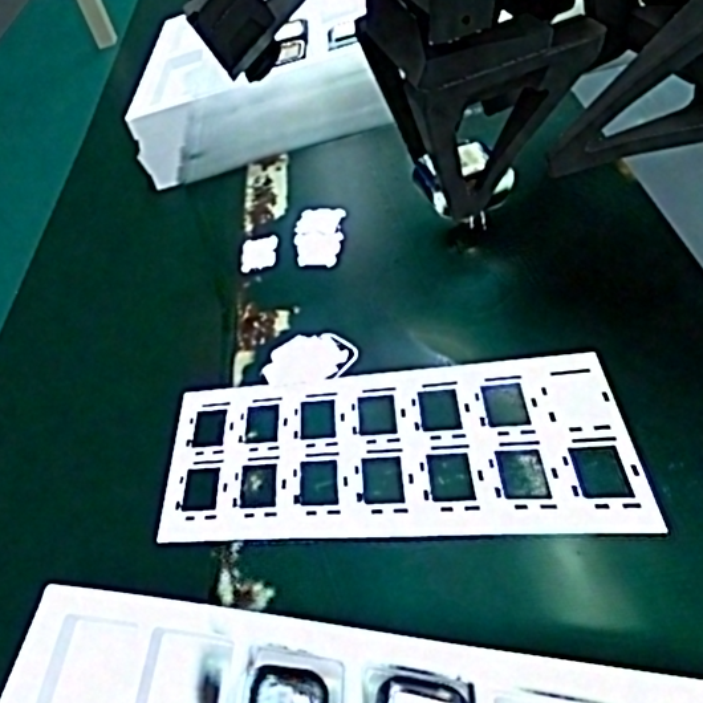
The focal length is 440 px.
**Question:** How far apart, point to point, are the white sheet near column 580, row 397 and the spot at pixel column 49, row 177? Reply in plain English.
**Answer:** I get 67.1 centimetres.

**Question:** If you measured straight from the spot at pixel column 511, row 431 to the spot at pixel column 210, row 66 with a ruler, what would you get? Reply in plain English.
**Answer:** 49.0 centimetres or so.

**Question:** Can you tell how far the white sheet near column 580, row 397 is from the camera? Reply in plain English.
**Answer:** I'd estimate 29.6 centimetres.

**Question:** depth of the spot at pixel column 543, row 120
Reply in plain English.
**Answer:** About 22.1 centimetres.

**Question:** Could you estimate how far the spot at pixel column 383, row 641 is from the camera? Reply in plain English.
**Answer:** Depth: 19.3 centimetres.

**Question:** Estimate the camera's range to the spot at pixel column 53, row 146. Reply in plain English.
**Answer:** It's 64.6 centimetres away.

**Question:** Tell me: the spot at pixel column 511, row 431 or the spot at pixel column 308, row 629, which is nearer the camera? Reply in plain English.
**Answer:** The spot at pixel column 308, row 629, by the look of it.

